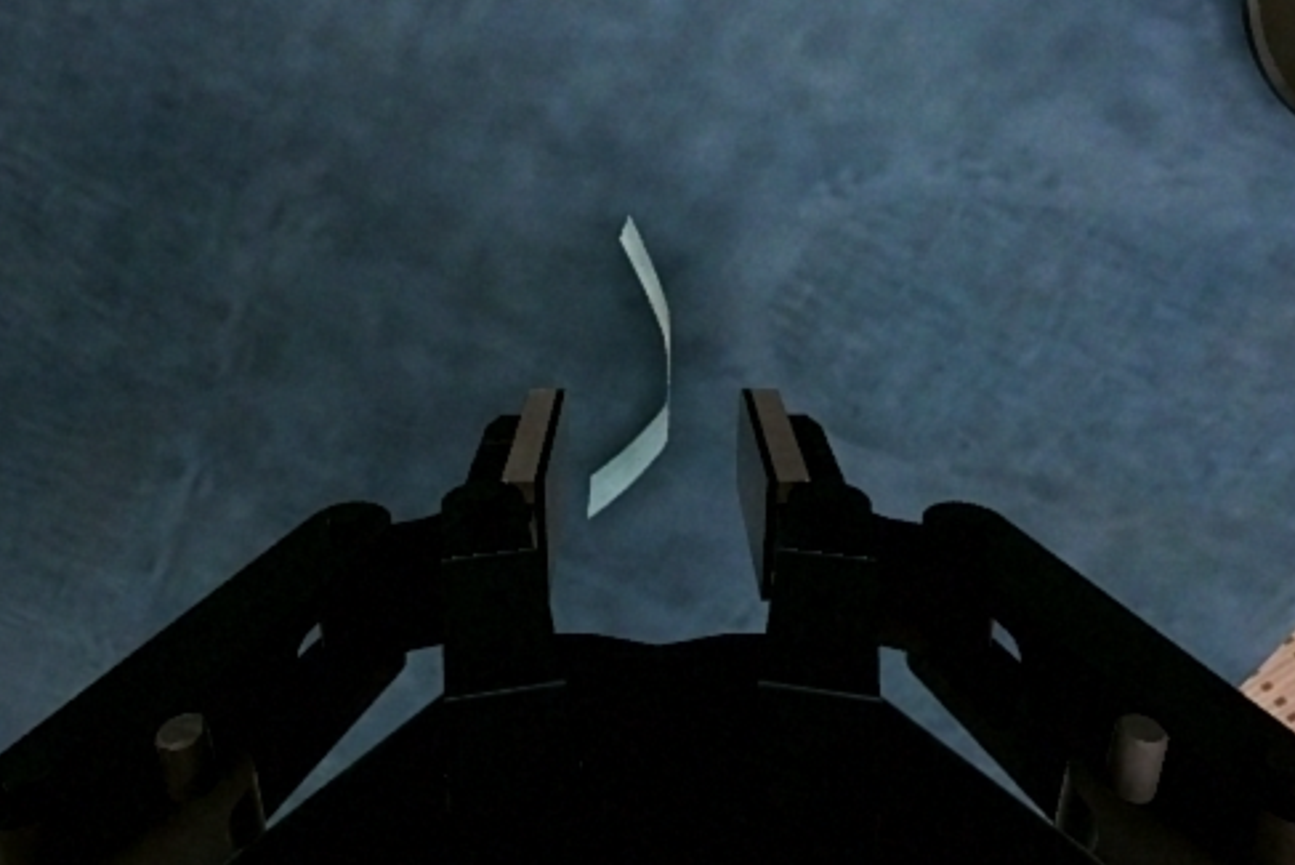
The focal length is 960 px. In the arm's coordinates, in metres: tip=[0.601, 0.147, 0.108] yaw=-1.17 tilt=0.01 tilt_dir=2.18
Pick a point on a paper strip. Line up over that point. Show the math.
Paper strip: at (602, 483)
Where the gripper would land: (654, 343)
Error right in the image: about -0.012 m
Error up in the image: about -0.033 m
Image right, in the arm's axes = (cos(yaw), sin(yaw)) = (cos(-1.17), sin(-1.17)) = (0.390, -0.921)
Image up, in the arm's axes = (-sin(yaw), cos(yaw)) = (0.921, 0.390)
Move = error right * image right + error up * image up = -0.012 * (0.390, -0.921) + (-0.033) * (0.921, 0.390) = (-0.035, -0.002) m
Goal = tip + move = (0.601, 0.147) + (-0.035, -0.002) = (0.566, 0.145) m
Distance to move = sqrt((-0.035)^2 + (-0.002)^2) = 0.035 m
Lined up before moving (within 0.02 m)? 0.035 >= 0.02, so no
